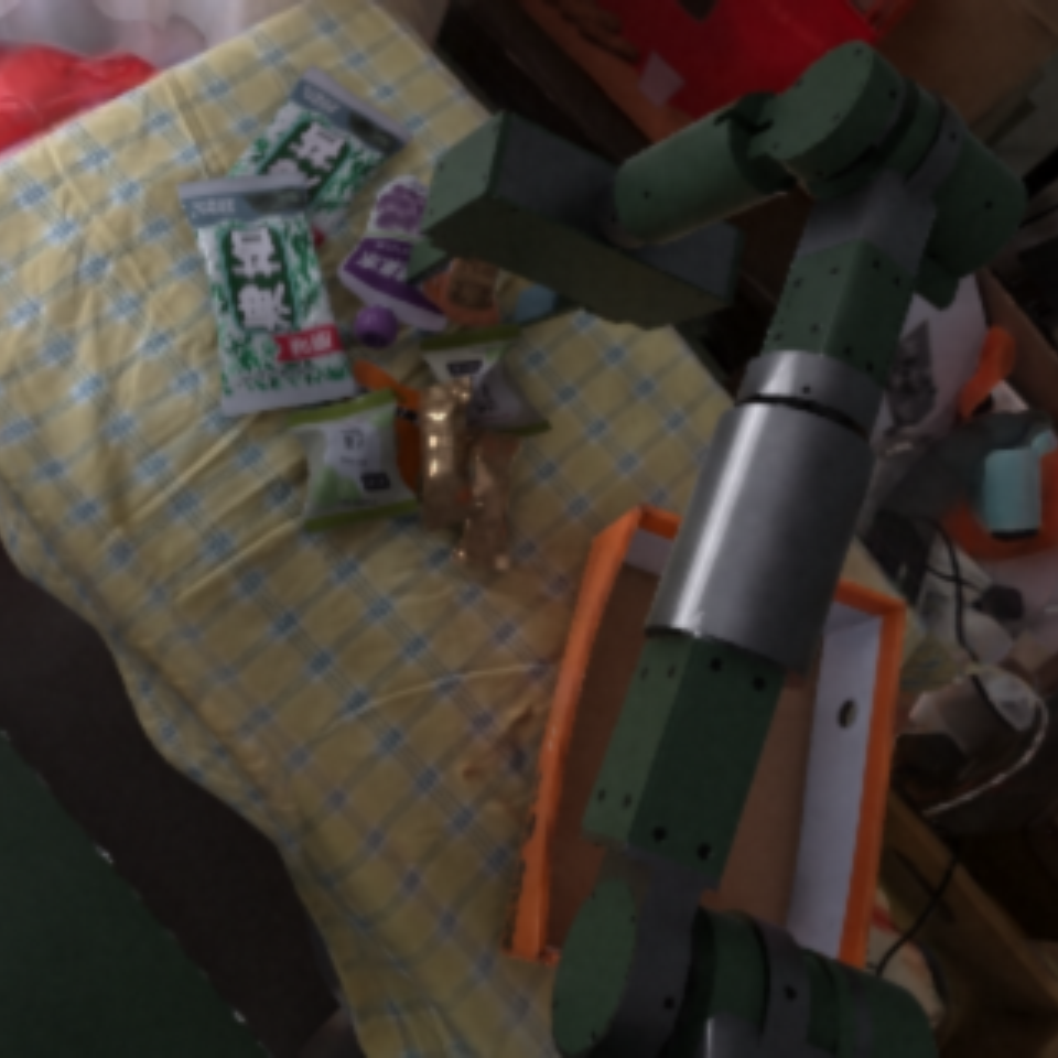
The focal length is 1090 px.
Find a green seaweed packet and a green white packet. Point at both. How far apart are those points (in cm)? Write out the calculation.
Green seaweed packet: at (289, 328), depth ≈ 65.3 cm
Green white packet: at (352, 434), depth ≈ 62.7 cm
Offset across the image ≈ 7.6 cm
Depth offset = 65.3 − 62.7 = 2.6 cm
Distance = √(offset across the image² + depth offset²) = √(7.6² + 2.6²) = 8.0 cm
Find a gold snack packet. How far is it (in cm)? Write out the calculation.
Position in the image: (441, 401)
Opposite edges: (441, 384), (452, 524)
Size in pixels = √((452 − 441)² + (524 − 384)²) = 140 px
True size ≈ 8.7 cm
Distance from the camera = focal length × true size / size in pixels = 1090 × 8.7 / 140 = 67.7 cm
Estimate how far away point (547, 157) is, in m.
0.525
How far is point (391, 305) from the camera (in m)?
0.678
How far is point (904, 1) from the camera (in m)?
0.810
